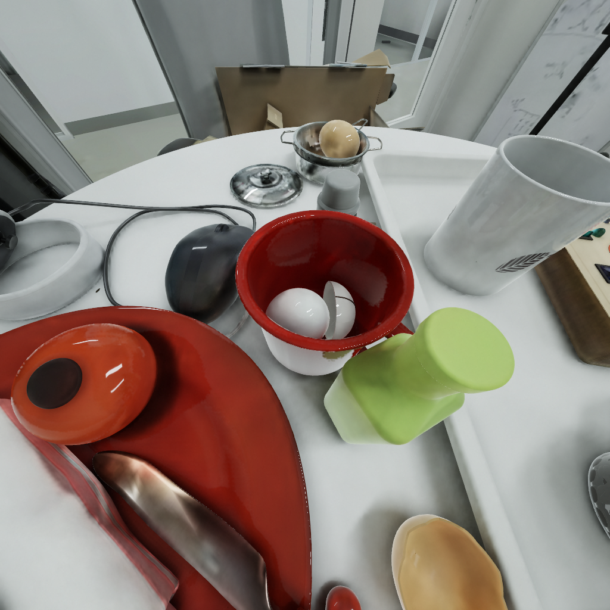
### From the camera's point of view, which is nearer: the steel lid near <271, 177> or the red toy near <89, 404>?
red toy

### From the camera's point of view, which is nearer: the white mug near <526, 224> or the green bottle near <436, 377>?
green bottle

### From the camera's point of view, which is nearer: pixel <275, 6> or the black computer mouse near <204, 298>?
black computer mouse near <204, 298>

